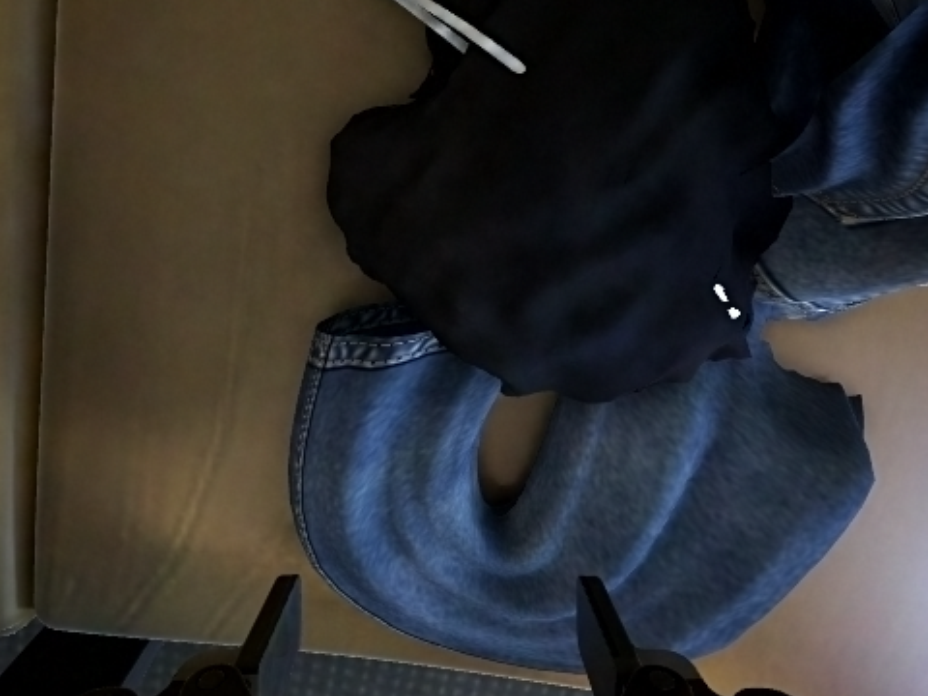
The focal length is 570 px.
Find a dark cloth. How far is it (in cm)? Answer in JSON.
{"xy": [611, 155], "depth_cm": 19.4}
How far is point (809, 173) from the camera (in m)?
0.208
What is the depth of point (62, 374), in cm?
30.9
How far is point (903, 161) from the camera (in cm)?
18.0
